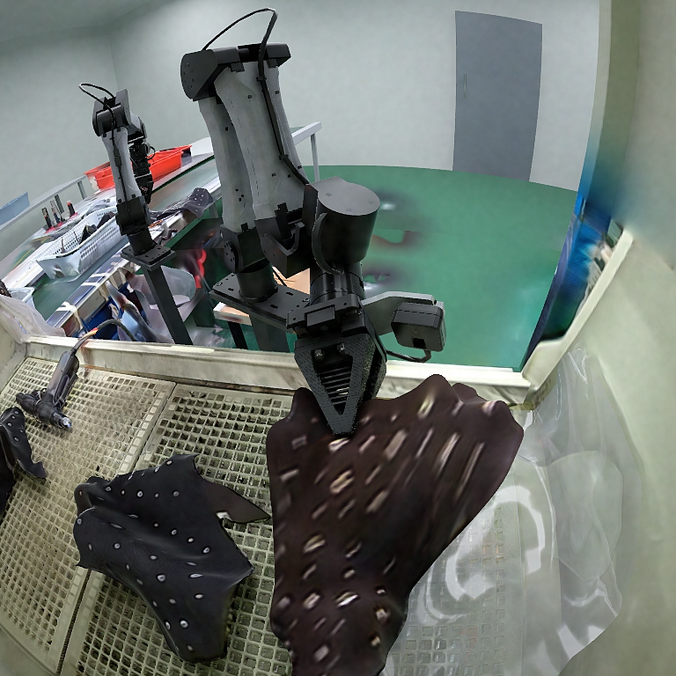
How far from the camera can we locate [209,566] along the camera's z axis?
0.249 m

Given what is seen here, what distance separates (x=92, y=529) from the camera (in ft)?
0.715

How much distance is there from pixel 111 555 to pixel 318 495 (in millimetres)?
200

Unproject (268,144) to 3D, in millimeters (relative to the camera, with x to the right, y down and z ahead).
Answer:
(-74, -203, 314)

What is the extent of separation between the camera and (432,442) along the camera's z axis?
0.229m

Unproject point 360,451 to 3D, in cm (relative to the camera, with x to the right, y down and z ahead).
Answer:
(1.7, 8.6, 24.9)

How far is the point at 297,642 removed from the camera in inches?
7.66

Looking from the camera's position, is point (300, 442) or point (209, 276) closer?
point (300, 442)

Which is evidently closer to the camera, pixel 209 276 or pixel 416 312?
pixel 416 312

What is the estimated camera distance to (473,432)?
21.1cm

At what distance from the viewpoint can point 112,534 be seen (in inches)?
8.98

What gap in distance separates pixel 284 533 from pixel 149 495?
0.173m

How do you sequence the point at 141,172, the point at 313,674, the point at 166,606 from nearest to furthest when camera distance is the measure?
the point at 313,674 < the point at 166,606 < the point at 141,172

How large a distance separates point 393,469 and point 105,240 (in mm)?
1219

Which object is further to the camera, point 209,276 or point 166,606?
point 209,276

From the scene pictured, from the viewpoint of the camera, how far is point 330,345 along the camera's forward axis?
279 mm

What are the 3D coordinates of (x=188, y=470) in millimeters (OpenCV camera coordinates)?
(-155, 138, 314)

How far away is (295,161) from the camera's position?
0.339m

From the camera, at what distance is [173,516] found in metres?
0.300

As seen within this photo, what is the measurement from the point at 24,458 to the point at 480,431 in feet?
1.878

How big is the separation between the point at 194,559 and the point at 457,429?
26.1 cm

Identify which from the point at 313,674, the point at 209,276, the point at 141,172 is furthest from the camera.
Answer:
the point at 209,276

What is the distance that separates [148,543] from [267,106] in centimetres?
44.8
